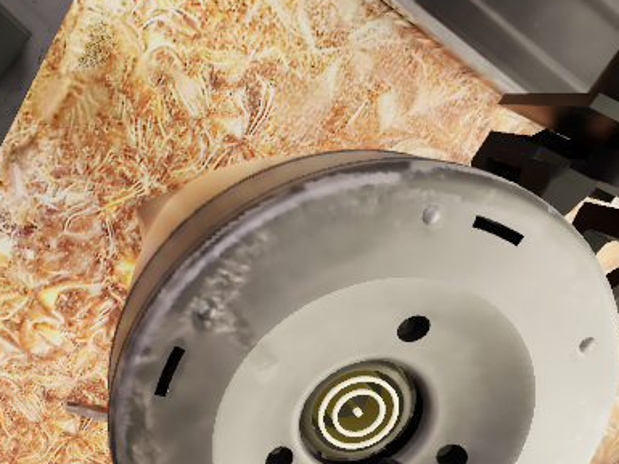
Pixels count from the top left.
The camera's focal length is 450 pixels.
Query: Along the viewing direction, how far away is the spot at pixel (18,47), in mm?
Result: 735 millimeters
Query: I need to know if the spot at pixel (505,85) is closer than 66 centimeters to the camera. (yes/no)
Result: yes
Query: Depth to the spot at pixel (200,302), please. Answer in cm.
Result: 10.4 centimeters
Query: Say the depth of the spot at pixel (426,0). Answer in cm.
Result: 32.1 centimeters
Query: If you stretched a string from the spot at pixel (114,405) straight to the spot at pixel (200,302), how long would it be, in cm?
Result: 3.6 centimeters
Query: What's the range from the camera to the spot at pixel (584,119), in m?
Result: 0.250 meters
